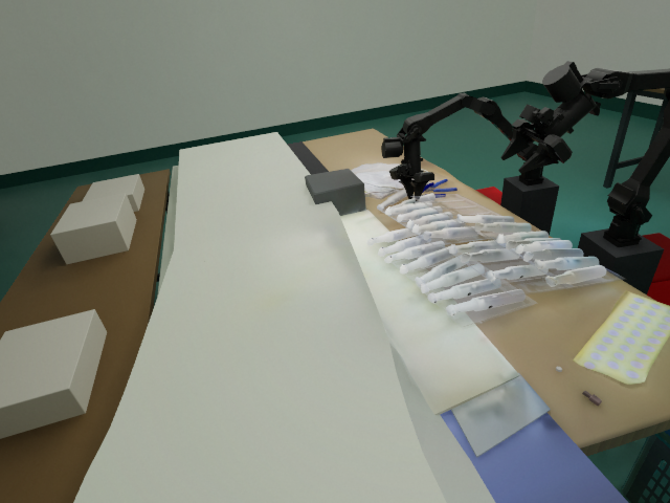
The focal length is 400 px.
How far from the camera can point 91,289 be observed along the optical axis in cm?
122.0

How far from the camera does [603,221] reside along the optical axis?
265.4 cm

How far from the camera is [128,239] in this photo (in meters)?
1.434

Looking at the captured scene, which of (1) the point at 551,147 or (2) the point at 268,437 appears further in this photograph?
(1) the point at 551,147

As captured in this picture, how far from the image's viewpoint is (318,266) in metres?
1.054

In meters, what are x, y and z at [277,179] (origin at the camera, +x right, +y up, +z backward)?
(-0.226, 0.283, -1.599)

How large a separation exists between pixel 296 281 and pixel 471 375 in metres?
0.456

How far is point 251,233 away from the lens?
125.1 centimetres

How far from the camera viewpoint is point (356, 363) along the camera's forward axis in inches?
29.88

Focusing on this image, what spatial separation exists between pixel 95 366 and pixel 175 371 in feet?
0.896

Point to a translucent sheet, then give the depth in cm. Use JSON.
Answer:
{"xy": [492, 414], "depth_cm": 71.5}

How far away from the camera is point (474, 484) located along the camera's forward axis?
0.605 meters

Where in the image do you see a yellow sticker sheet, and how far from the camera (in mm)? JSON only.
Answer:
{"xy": [625, 332], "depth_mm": 850}

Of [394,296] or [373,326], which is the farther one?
[394,296]

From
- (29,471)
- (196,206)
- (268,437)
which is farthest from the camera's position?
(196,206)

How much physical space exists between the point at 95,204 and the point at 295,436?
1264 mm

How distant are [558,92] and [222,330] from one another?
2.952 ft

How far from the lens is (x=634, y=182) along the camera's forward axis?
1.045 metres

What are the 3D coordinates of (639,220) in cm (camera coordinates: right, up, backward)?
(80.1, 8.1, -106.2)
